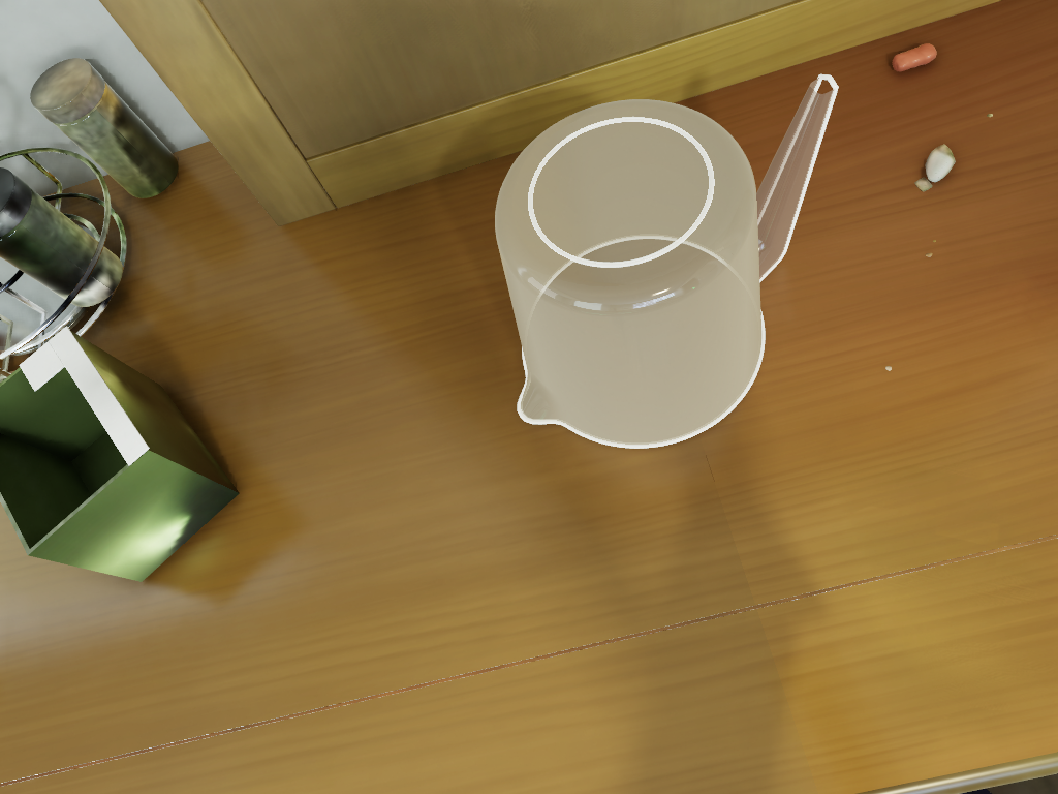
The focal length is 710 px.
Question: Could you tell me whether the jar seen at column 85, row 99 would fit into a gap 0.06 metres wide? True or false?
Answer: true

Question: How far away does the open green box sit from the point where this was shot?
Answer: Around 0.337 metres.

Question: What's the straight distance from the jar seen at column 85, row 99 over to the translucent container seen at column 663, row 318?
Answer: I get 0.401 metres.

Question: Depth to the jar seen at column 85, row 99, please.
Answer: It's roughly 0.442 metres from the lens.

